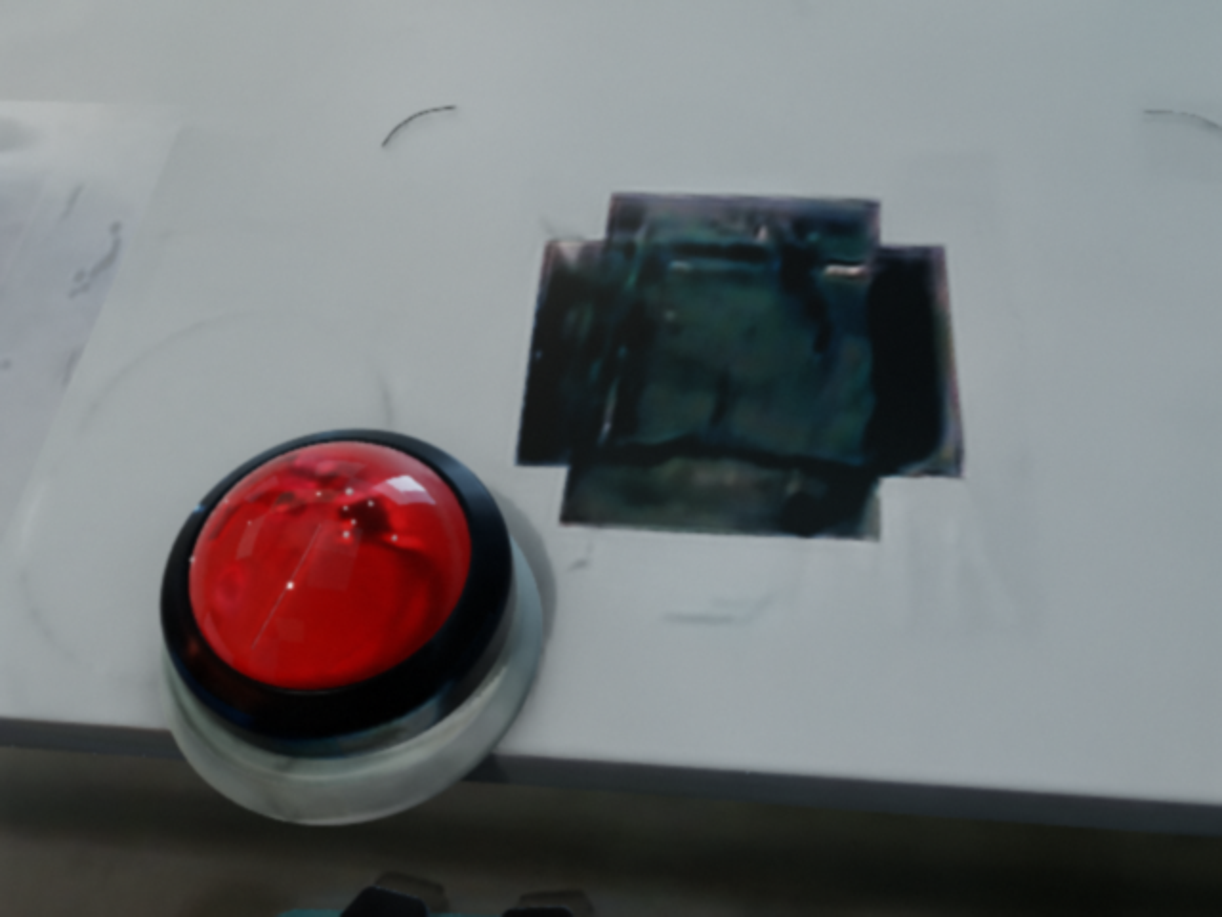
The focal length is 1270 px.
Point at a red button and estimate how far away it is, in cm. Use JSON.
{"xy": [411, 619], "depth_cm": 34.3}
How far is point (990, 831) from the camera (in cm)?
109.4
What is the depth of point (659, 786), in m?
0.383
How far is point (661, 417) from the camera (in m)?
0.438
